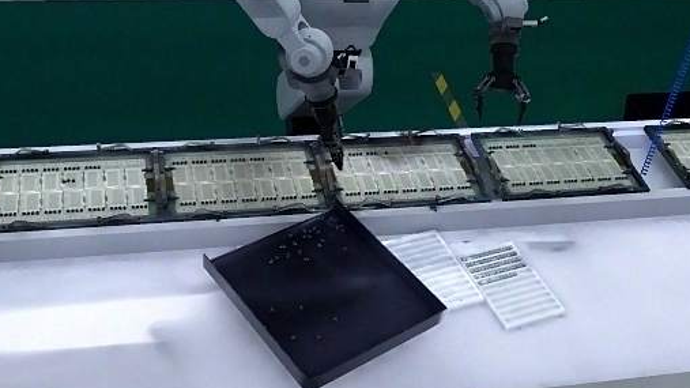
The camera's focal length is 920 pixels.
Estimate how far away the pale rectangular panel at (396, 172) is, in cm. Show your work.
Real span ≈ 30.4 cm
Endpoints: (336, 176), (462, 169)
Span in the image = sqrt((462 - 336)^2 + (176 - 169)^2) = 126 px
Distance = focal length * real span / span in the image = 920 * 30.4 / 126 = 222.0 cm
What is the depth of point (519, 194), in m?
2.12
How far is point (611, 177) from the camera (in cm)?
220.2
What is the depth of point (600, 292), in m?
1.98
